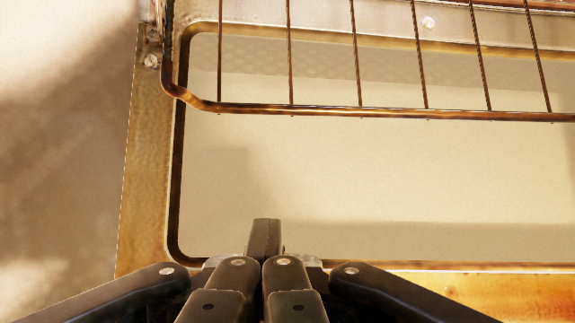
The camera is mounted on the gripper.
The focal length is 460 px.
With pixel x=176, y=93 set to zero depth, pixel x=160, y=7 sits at 11 cm.
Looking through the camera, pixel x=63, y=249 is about 29 cm away.
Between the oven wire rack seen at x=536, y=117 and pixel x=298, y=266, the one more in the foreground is pixel x=298, y=266.
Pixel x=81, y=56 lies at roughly 33 cm from the camera.
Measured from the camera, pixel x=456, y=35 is 29 cm away.
